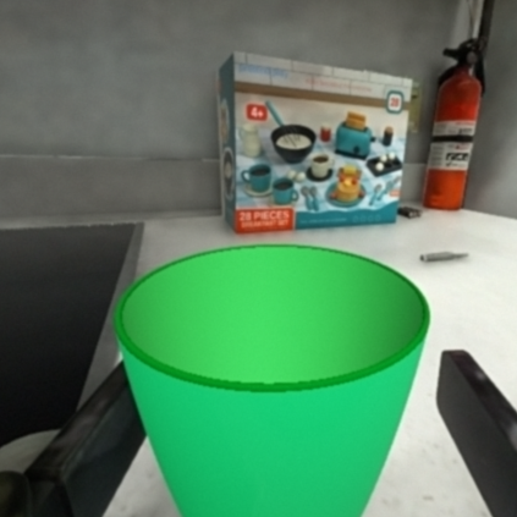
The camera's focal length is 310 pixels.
Prompt: Determine the physical width of the toy kitchen set box. Measure in centimeters. Round it.
Response: 30 centimetres

Prompt: How far off is the green cup located at 254,403 from the fire extinguisher located at 441,182 in centimeters? Round it.
Response: Roughly 73 centimetres in a straight line.

Prompt: Depth to the green cup located at 254,403, please. Measure in centimeters. Round it.
Response: Approximately 5 centimetres.

Prompt: Okay, the toy kitchen set box versus the fire extinguisher: which one's closer to the camera?
Response: Should be the toy kitchen set box.

